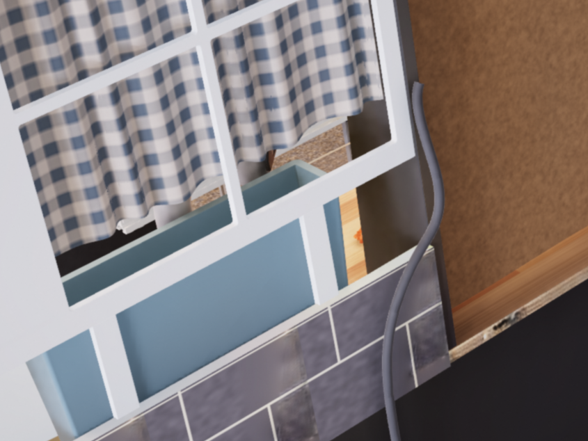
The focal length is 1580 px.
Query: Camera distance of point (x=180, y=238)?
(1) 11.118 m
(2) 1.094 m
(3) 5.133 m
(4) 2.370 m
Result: (2) 1.094 m
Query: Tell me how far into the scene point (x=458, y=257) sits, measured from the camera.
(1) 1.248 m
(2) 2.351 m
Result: (1) 1.248 m
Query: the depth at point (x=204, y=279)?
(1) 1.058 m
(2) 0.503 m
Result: (1) 1.058 m
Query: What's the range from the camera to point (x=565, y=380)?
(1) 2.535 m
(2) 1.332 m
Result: (2) 1.332 m
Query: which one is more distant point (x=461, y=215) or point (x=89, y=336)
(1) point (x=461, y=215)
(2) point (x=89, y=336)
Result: (1) point (x=461, y=215)
